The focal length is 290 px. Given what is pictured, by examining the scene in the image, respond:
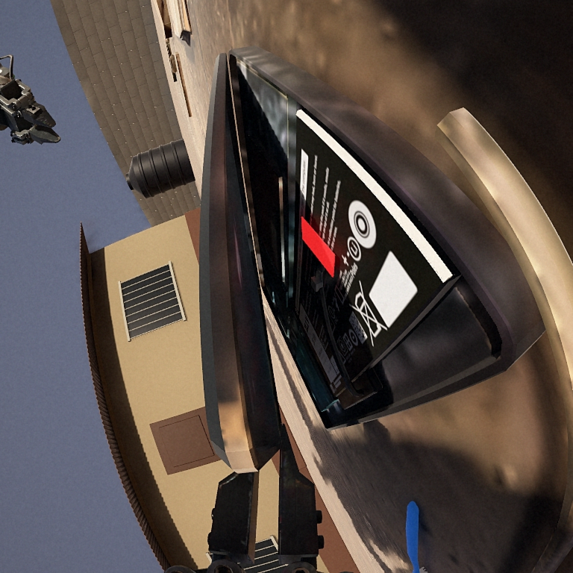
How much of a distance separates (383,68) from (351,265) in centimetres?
7.2

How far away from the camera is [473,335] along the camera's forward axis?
0.064 m

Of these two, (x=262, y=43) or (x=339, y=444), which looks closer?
(x=262, y=43)

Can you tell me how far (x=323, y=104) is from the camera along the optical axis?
0.083 m

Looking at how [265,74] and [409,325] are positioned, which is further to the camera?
[265,74]

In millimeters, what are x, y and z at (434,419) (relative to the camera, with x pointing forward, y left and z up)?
(112, -70, -63)

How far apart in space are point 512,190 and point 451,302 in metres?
0.041

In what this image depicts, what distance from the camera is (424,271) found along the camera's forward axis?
66 millimetres

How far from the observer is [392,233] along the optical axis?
0.074 metres

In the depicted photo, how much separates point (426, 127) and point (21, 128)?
44.0cm

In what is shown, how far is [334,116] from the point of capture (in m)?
0.078

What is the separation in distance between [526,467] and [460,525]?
89 millimetres

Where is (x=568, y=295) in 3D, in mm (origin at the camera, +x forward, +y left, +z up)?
(29, -44, -1)

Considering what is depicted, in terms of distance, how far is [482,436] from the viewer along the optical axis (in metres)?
0.080

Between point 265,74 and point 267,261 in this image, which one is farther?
point 267,261

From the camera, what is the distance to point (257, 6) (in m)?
0.115

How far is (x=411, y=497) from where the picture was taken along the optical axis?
164mm
